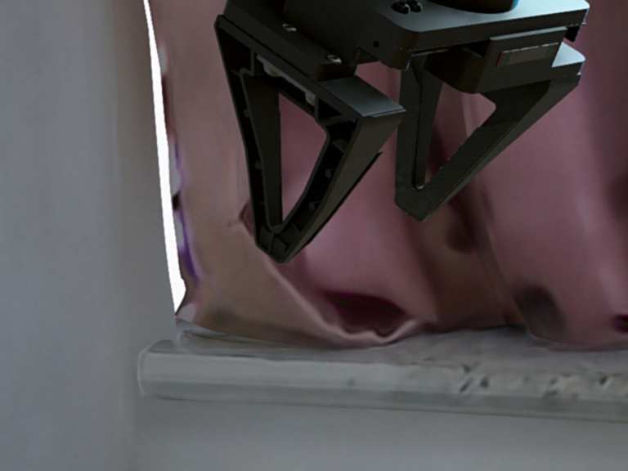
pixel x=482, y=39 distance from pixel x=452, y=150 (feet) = 3
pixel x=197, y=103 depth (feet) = 4
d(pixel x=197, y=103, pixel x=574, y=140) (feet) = 1
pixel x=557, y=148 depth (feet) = 4
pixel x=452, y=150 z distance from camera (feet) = 4
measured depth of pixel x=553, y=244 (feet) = 4
